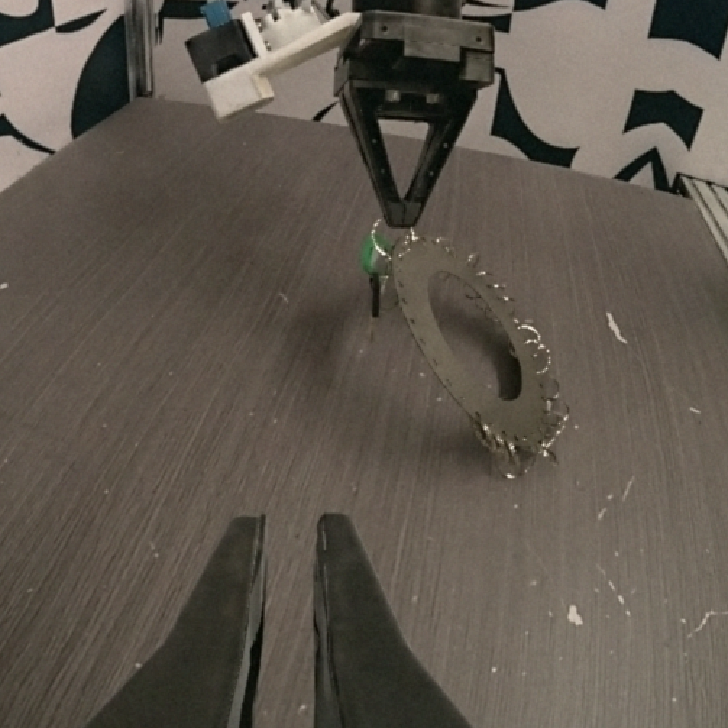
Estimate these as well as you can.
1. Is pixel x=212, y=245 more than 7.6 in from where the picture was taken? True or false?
True.
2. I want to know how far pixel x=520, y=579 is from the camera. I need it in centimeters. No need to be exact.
Approximately 27 cm.
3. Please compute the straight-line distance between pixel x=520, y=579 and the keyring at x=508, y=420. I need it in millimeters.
Approximately 83 mm.
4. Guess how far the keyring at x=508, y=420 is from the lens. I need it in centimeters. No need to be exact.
Approximately 30 cm.
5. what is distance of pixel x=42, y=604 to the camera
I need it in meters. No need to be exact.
Approximately 0.23 m.
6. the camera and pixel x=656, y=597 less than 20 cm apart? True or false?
False.
